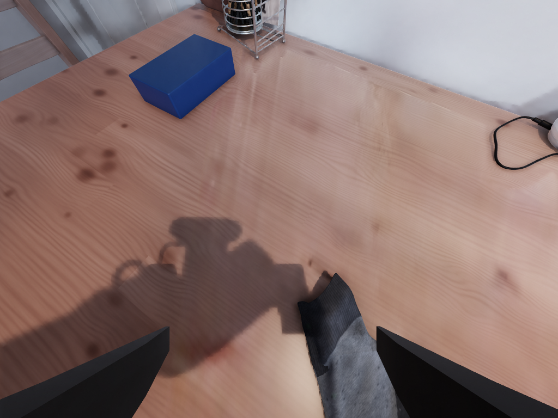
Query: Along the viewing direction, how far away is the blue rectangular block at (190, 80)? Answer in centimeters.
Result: 31.2 cm
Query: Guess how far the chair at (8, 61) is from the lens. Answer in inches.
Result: 24.7 in
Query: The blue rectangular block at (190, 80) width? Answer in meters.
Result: 0.101 m
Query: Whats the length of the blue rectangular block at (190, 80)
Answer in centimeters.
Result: 17.0 cm
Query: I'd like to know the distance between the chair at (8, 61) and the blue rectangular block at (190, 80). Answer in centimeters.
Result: 81.9 cm
